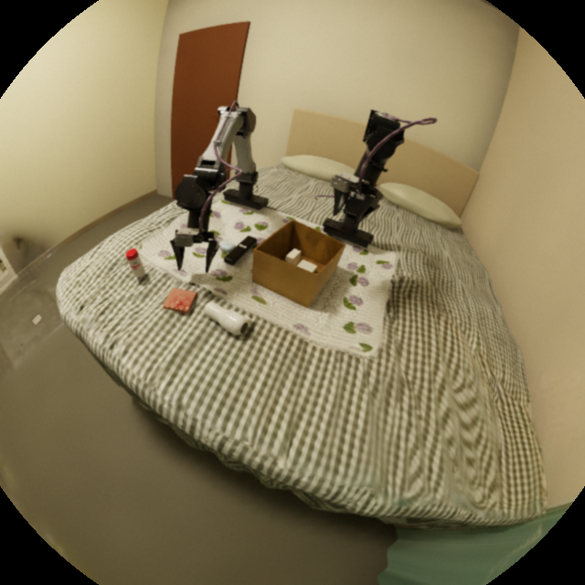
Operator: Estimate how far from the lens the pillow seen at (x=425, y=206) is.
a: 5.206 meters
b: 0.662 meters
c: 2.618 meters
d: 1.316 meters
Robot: d
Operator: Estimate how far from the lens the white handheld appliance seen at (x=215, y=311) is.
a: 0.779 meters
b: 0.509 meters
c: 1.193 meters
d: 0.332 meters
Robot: b
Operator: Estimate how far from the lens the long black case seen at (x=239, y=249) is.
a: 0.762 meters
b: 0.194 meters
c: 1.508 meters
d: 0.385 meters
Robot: a
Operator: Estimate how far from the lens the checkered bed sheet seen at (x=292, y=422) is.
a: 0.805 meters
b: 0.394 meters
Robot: b
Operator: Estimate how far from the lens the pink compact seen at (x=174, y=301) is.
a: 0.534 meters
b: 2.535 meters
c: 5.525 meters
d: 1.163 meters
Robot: a
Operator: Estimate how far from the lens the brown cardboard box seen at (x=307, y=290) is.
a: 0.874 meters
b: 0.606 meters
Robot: b
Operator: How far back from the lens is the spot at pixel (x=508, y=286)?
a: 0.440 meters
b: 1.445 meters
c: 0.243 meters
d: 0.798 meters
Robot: d
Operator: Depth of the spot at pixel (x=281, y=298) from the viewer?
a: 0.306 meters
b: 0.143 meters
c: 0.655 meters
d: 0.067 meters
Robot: c
